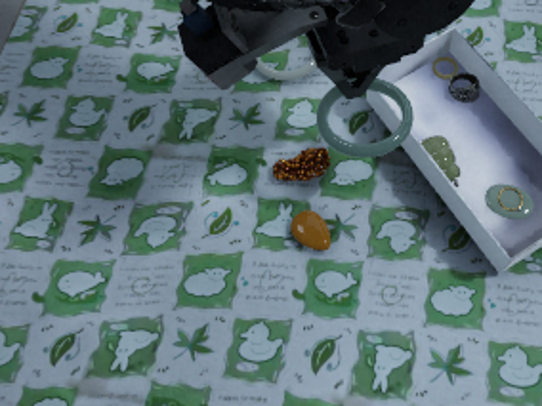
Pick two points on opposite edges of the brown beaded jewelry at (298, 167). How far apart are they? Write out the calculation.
Real size ~ 5.0 cm
Edges: (275, 176), (329, 157)
Size in the image = sqrt((329 - 275)**2 + (176 - 157)**2) = 57 px
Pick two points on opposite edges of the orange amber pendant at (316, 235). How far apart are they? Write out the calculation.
Real size ~ 3.7 cm
Edges: (296, 215), (328, 247)
Size in the image = sqrt((328 - 296)**2 + (247 - 215)**2) = 45 px
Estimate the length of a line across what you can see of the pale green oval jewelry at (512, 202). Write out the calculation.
Real size ~ 3.8 cm
Edges: (484, 202), (532, 202)
Size in the image = 532 - 484 = 48 px
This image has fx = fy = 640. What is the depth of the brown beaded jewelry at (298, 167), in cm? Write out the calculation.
Distance = focal length * real size / size in the image = 640 * 5.0 / 57 = 56.1 cm
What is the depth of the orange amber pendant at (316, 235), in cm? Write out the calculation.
Distance = focal length * real size / size in the image = 640 * 3.7 / 45 = 52.6 cm
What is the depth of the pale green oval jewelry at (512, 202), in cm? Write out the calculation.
Distance = focal length * real size / size in the image = 640 * 3.8 / 48 = 50.7 cm
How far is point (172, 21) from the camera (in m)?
0.638
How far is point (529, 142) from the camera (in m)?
0.553
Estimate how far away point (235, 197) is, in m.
0.551
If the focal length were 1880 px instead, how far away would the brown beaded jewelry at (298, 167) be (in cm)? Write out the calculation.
Distance = focal length * real size / size in the image = 1880 * 5.0 / 57 = 164.9 cm
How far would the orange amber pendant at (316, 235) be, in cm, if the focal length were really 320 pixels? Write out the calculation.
Distance = focal length * real size / size in the image = 320 * 3.7 / 45 = 26.3 cm
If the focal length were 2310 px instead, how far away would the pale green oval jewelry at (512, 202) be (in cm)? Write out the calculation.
Distance = focal length * real size / size in the image = 2310 * 3.8 / 48 = 182.9 cm
